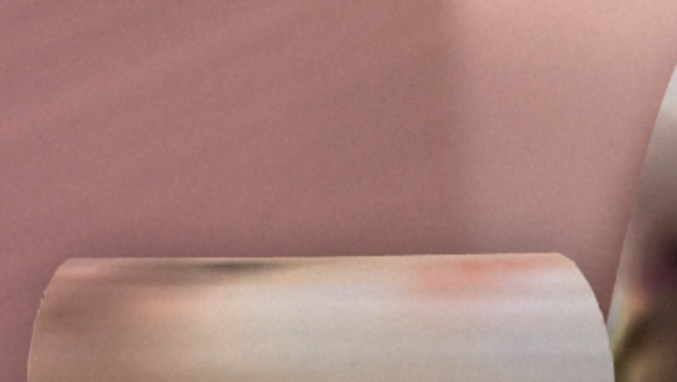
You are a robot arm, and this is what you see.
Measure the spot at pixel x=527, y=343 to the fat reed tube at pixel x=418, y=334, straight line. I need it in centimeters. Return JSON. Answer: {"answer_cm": 1.2}
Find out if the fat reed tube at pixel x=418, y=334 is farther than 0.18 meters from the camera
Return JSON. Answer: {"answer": false}
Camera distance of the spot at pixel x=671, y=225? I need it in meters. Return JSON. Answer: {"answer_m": 0.117}
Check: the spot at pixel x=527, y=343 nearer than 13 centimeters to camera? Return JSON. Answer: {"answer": true}
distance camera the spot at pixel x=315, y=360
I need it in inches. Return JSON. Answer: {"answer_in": 3.0}
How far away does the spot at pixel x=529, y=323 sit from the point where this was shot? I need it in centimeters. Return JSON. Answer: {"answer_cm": 8.1}
